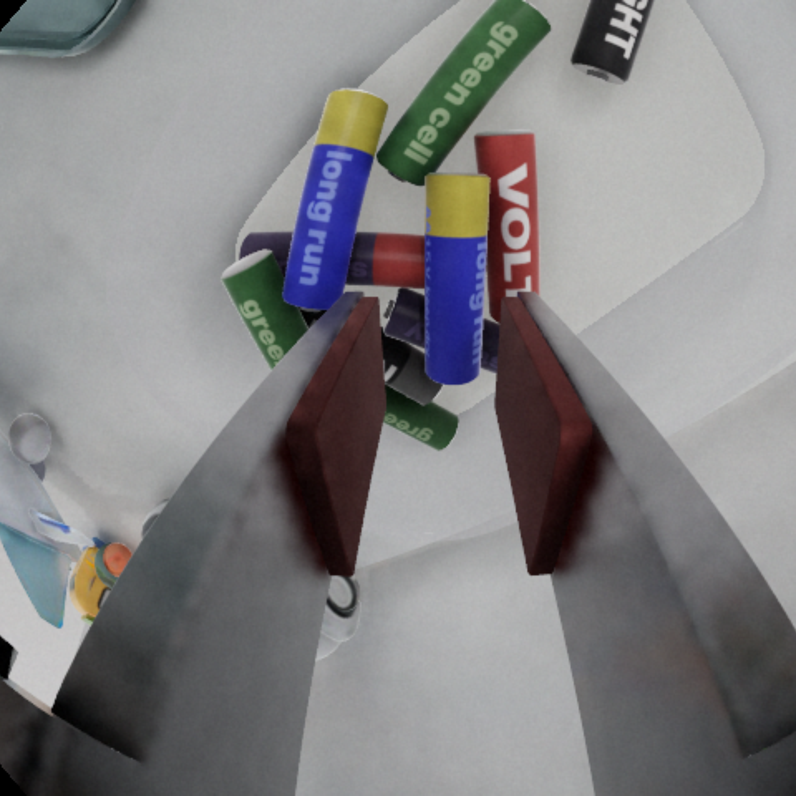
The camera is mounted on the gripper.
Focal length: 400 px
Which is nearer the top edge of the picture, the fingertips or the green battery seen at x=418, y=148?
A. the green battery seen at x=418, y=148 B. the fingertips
A. the green battery seen at x=418, y=148
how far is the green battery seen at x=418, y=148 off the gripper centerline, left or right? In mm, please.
left: 4 millimeters
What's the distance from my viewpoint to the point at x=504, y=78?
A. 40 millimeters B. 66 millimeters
B. 66 millimeters
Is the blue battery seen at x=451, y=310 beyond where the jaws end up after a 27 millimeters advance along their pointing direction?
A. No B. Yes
A. No
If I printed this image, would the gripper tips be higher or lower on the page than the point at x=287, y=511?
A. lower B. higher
B. higher
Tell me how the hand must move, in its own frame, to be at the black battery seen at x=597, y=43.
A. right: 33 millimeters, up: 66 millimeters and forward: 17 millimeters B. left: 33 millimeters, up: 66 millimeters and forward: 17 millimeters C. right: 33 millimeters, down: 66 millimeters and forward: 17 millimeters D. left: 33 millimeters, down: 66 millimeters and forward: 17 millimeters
A. right: 33 millimeters, up: 66 millimeters and forward: 17 millimeters
